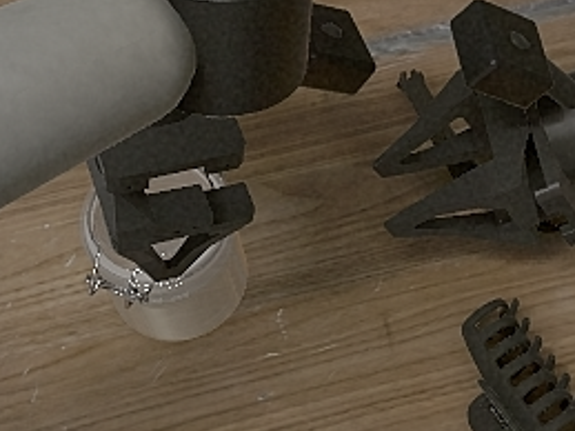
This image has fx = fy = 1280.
- Distance of point (323, 129) from the lens (mm)? Leave out the unit.
= 798
- What's the distance to point (267, 218) from the camera position (mm)? Leave out the unit.
= 771
- depth check: point (52, 163) vs point (180, 247), which is farther
= point (180, 247)
